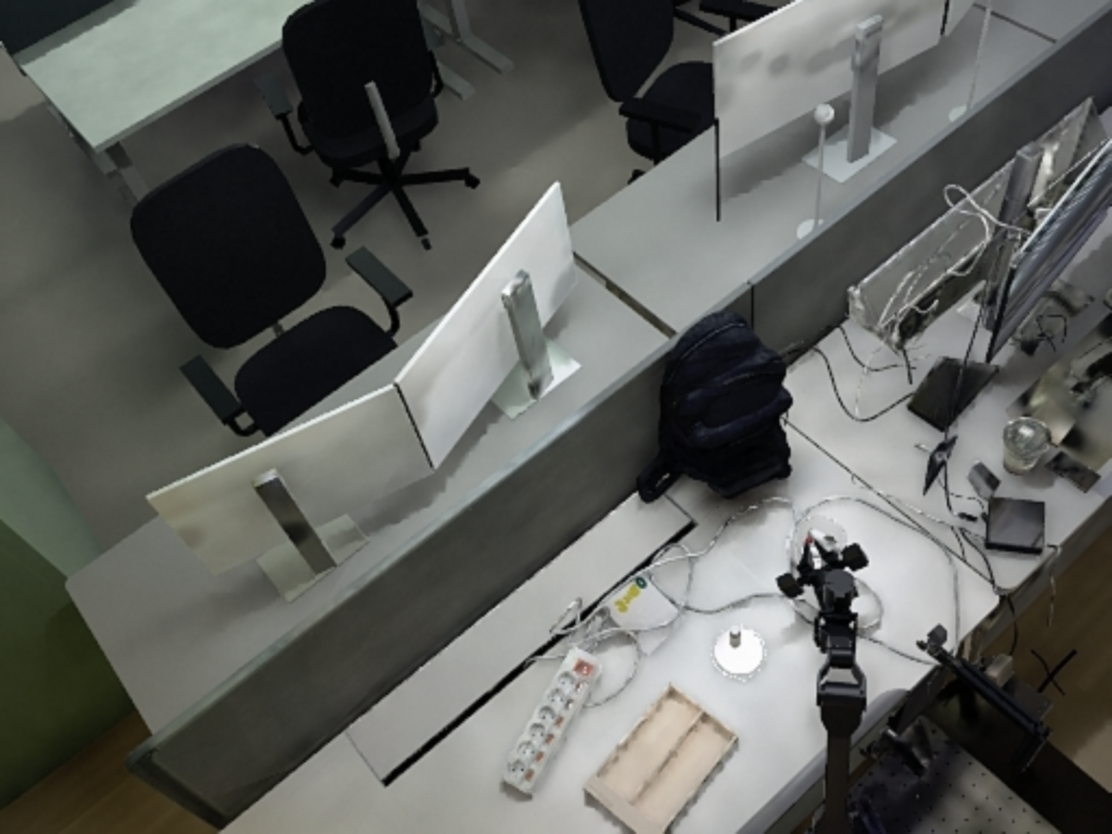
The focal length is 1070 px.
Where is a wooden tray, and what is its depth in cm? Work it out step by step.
Pixel: (665, 763)
Endpoints: (617, 817), (707, 710)
Span in the image = √((707 - 617)² + (817 - 710)²) = 140 px
True span ≈ 28.6 cm
Depth = focal length × true span / span in the image = 1070 × 28.6 / 140 = 218.6 cm
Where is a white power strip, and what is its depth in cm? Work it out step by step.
Pixel: (561, 709)
Endpoints: (514, 785), (592, 645)
Span in the image = √((592 - 514)² + (785 - 645)²) = 160 px
True span ≈ 33.7 cm
Depth = focal length × true span / span in the image = 1070 × 33.7 / 160 = 225.4 cm
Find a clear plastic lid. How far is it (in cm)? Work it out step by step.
Pixel: (743, 659)
Endpoints: (710, 652), (766, 652)
Span in the image = 766 - 710 = 56 px
True span ≈ 11.9 cm
Depth = focal length × true span / span in the image = 1070 × 11.9 / 56 = 227.4 cm
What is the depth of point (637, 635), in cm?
236.9
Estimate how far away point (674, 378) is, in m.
2.273
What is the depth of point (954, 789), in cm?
206.9
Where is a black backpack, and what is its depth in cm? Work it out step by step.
Pixel: (735, 433)
Endpoints: (660, 407), (790, 407)
Span in the image = 790 - 660 = 130 px
True span ≈ 28.1 cm
Depth = focal length × true span / span in the image = 1070 × 28.1 / 130 = 231.3 cm
